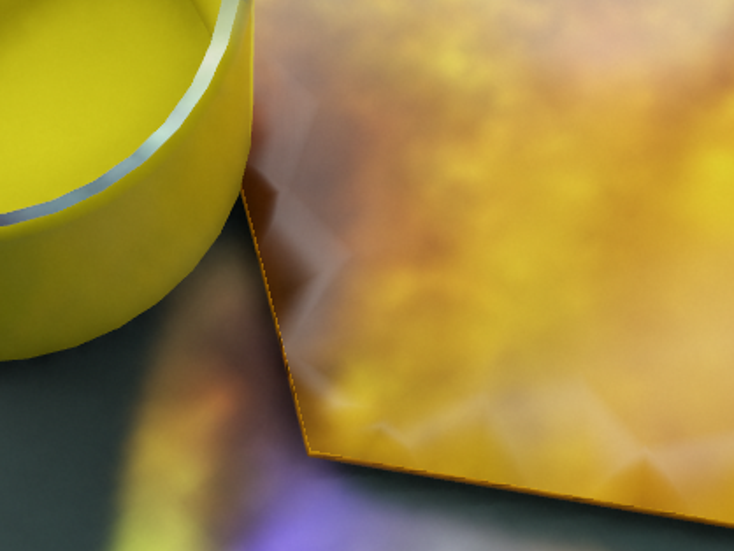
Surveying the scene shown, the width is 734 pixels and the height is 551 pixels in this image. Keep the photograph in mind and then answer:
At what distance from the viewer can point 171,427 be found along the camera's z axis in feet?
1.489

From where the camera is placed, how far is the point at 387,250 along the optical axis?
1.497ft

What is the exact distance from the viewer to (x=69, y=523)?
44.8 cm

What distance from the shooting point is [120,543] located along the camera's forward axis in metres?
0.448

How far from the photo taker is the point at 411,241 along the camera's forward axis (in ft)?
1.497

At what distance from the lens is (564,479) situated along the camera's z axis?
0.450m

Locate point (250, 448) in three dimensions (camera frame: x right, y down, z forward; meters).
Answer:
(-0.017, 0.025, 0.454)

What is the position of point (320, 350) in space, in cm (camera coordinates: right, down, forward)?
(-0.7, 1.1, 45.3)

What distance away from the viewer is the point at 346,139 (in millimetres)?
462

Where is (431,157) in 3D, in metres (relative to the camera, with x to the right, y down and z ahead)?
(0.009, -0.017, 0.460)

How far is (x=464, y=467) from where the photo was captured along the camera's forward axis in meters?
0.450

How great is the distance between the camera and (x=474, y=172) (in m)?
0.458

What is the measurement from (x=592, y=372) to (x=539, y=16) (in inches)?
2.16
